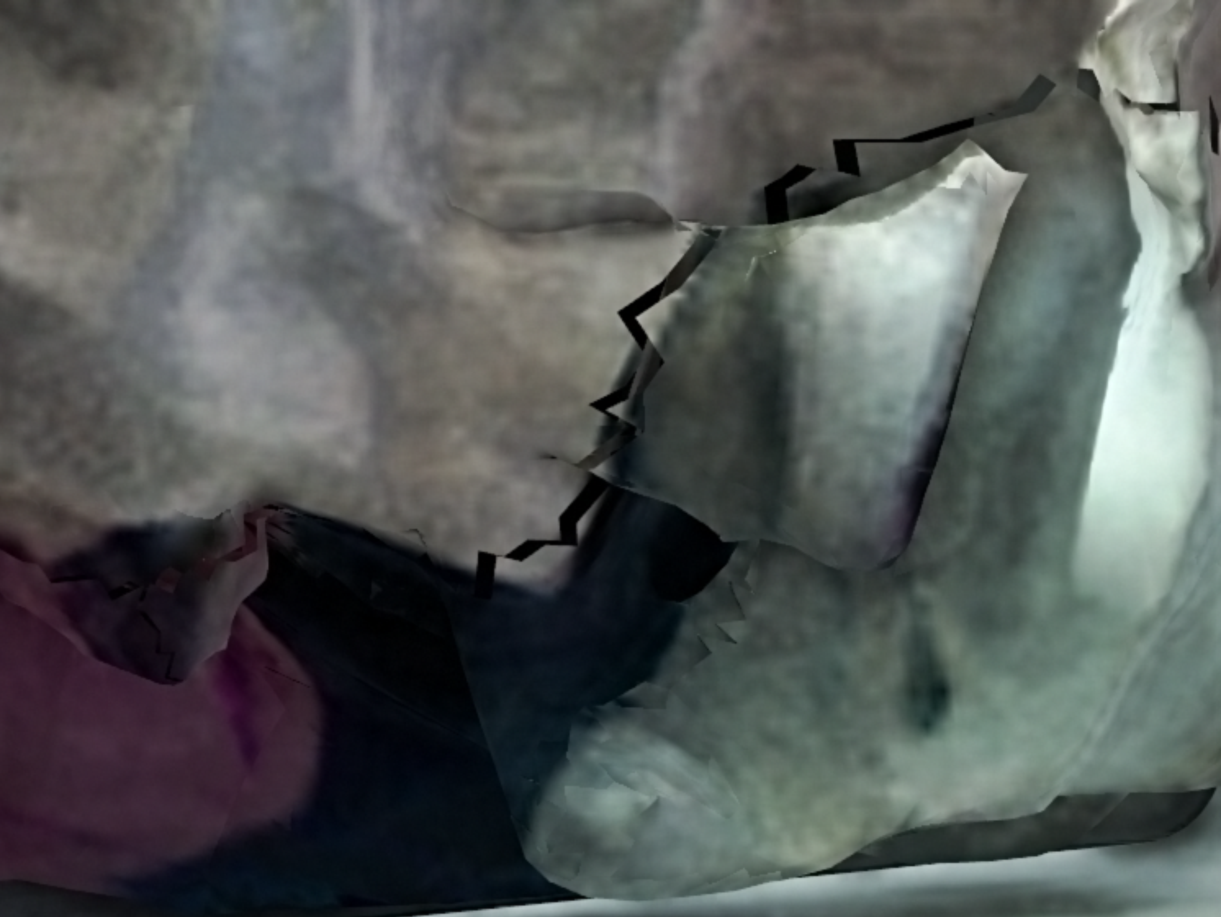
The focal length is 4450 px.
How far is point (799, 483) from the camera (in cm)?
46.4
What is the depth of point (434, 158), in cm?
45.9
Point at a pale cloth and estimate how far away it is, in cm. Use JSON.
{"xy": [822, 370], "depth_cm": 46.3}
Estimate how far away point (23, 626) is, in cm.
53.7
